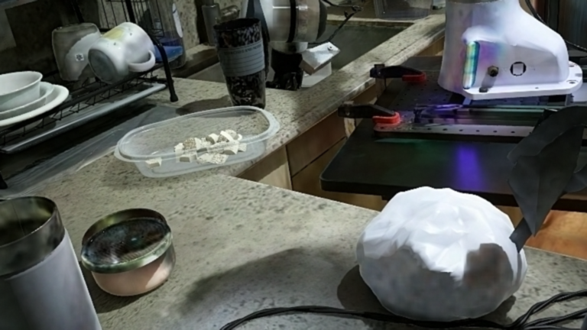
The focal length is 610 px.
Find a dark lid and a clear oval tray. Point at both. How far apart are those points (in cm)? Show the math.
Dark lid: pixel (116, 248), depth ≈ 67.6 cm
Clear oval tray: pixel (157, 137), depth ≈ 103.0 cm
Difference in the image plane ≈ 14.3 cm
Depth difference = 103.0 - 67.6 = 35.4 cm
Straight-line distance = √(difference in the image plane² + depth difference²) = √(14.3² + 35.4²) = 38.2 cm
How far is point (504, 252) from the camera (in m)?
0.547
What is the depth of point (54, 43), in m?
1.229
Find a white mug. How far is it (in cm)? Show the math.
Location: (117, 50)
Edges: (91, 68), (150, 38)
Size in pixels = √((150 - 91)² + (68 - 38)²) = 66 px
Real size ≈ 13.0 cm
Depth = focal length × real size / size in pixels = 610 × 13.0 / 66 = 120.2 cm
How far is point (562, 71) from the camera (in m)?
0.928
